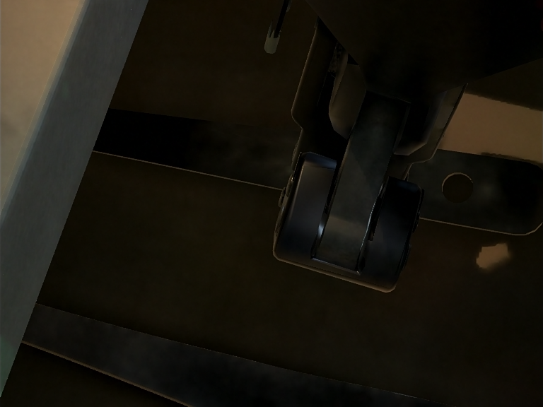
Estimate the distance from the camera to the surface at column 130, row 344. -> about 0.445m
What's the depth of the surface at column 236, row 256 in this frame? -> about 0.472m
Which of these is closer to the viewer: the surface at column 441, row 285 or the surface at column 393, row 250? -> the surface at column 393, row 250
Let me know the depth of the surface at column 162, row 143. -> about 0.455m
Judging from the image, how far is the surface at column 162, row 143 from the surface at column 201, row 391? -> about 0.069m
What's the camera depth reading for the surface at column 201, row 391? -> about 0.443m
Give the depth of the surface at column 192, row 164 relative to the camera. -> about 0.452m
